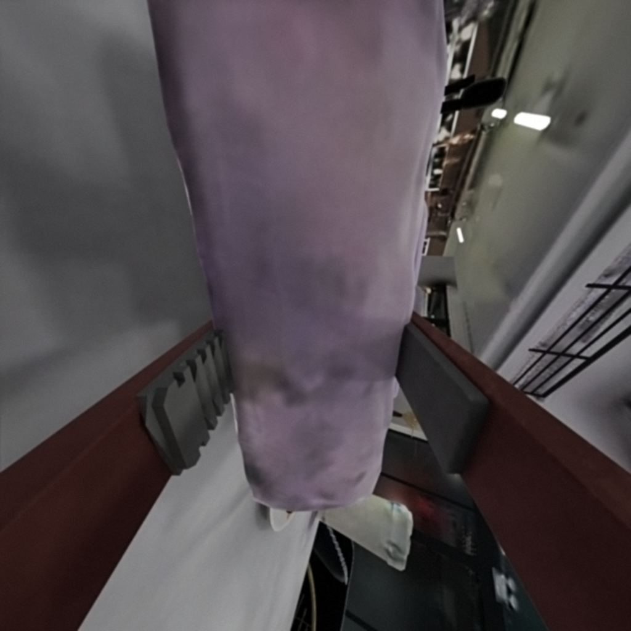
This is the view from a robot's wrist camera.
[request] How far is the spot at pixel (197, 379) to the spot at pixel (291, 129)? Measure in inches. Answer in a sentence.
[reply] They're about 2.0 in apart.
[request] How far is the spot at pixel (211, 217) to the spot at pixel (201, 406)? Measure in inches. Answer in a sentence.
[reply] They're about 1.6 in apart.
[request] How far is the spot at pixel (34, 565) to the spot at pixel (281, 403)? Measure in inches. Answer in a sentence.
[reply] They're about 1.8 in apart.
[request] How far from the camera would you say the spot at pixel (281, 403) is? Measure in inches. Tell me briefly.
[reply] Around 2.4 in.
[request] What is the distance between the camera and the spot at pixel (197, 379)? Measure in inches. Tell me briefly.
[reply] 1.7 in from the camera.
[request] Estimate the camera's range to the spot at pixel (201, 406). Measure in inches. Tell me briefly.
[reply] 1.8 in from the camera.
